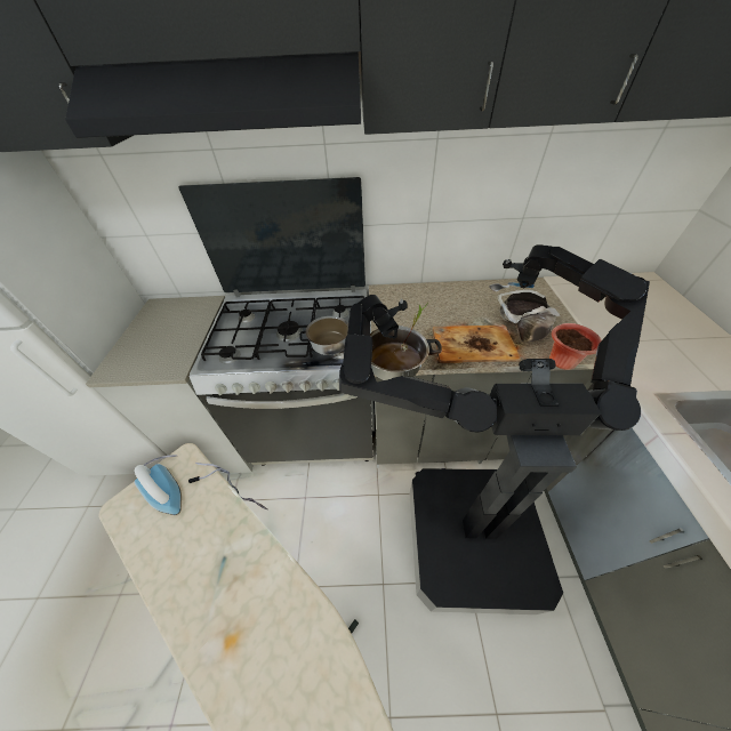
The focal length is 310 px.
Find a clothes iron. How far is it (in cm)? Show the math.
Pixel: (150, 480)
Edge pixels: (142, 465), (178, 514)
Size in pixels = sqrt((178 - 142)**2 + (514 - 465)**2) = 61 px
Real size ~ 20.6 cm
Depth = focal length * real size / size in pixels = 310 * 20.6 / 61 = 104.7 cm
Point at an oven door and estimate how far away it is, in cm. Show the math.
Pixel: (255, 423)
Edge pixels: (222, 428), (371, 422)
Size in pixels = sqrt((371 - 222)**2 + (428 - 422)**2) = 149 px
Real size ~ 74.8 cm
Depth = focal length * real size / size in pixels = 310 * 74.8 / 149 = 155.6 cm
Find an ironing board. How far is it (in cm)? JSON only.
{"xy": [244, 619], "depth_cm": 85.4}
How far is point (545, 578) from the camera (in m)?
1.361
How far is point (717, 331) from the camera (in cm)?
134.2
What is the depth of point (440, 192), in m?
1.345
